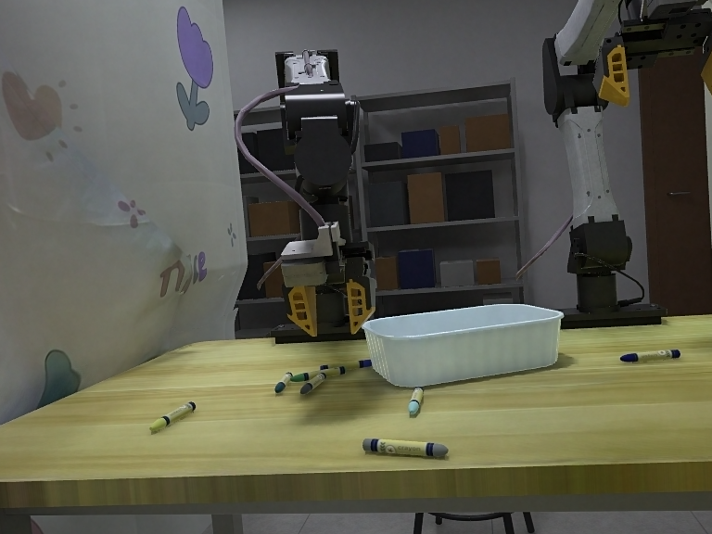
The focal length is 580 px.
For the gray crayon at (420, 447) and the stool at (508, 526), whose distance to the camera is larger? The stool
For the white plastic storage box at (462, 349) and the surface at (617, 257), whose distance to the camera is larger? The surface at (617, 257)
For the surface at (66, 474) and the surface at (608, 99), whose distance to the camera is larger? The surface at (608, 99)
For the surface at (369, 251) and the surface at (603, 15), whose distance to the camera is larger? The surface at (603, 15)
